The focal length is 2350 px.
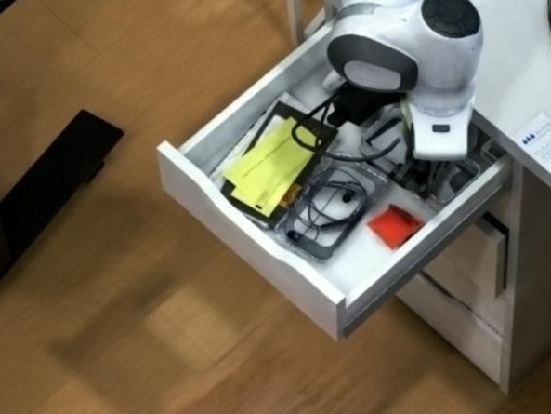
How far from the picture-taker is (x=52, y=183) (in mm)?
3669

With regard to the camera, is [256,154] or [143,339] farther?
[143,339]

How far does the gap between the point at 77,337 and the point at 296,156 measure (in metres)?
0.724

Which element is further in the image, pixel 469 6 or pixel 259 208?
pixel 259 208

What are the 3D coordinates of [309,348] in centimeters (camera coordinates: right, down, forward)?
(5.3, 21.7, 362.2)

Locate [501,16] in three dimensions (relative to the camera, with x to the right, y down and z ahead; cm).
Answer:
(28.8, -24.3, 301.1)

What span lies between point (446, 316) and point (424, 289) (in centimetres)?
5.3

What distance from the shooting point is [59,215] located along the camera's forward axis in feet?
12.335

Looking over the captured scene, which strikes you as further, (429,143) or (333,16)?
(333,16)

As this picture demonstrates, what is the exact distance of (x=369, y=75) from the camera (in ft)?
9.060

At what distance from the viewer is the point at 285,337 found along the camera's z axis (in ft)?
11.921

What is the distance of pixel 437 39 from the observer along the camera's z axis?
270.7 cm

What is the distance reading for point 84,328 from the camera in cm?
365.5

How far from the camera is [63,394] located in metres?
3.599

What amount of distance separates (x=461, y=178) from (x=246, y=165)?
0.278 meters

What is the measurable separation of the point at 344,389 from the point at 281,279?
0.656 metres

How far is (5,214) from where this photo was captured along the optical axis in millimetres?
3645

